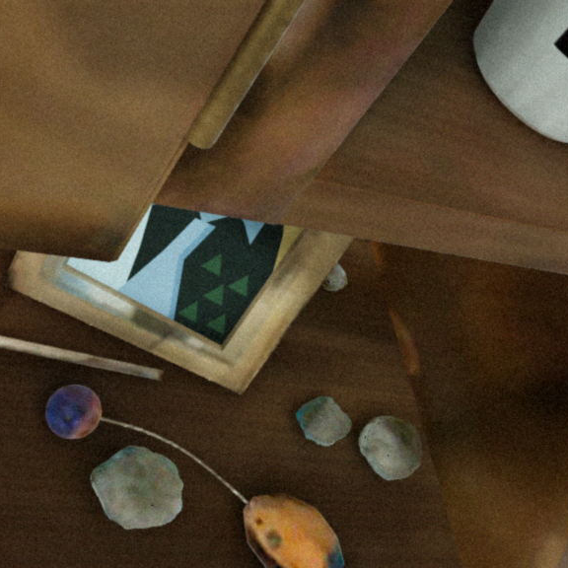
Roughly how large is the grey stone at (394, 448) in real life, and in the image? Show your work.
Physical size ~ 4.8 cm
Endpoints: (368, 422), (415, 469)
Size in the image = sqrt((415 - 368)**2 + (469 - 422)**2) = 66 px
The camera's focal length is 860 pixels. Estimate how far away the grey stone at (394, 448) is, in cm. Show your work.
Depth = focal length * physical size / size in the image = 860 * 4.8 / 66 = 62.5 cm
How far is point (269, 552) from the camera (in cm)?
51.2
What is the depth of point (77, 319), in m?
0.562
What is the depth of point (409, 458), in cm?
60.8
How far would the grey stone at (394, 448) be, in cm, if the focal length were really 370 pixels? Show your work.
Depth = focal length * physical size / size in the image = 370 * 4.8 / 66 = 26.9 cm
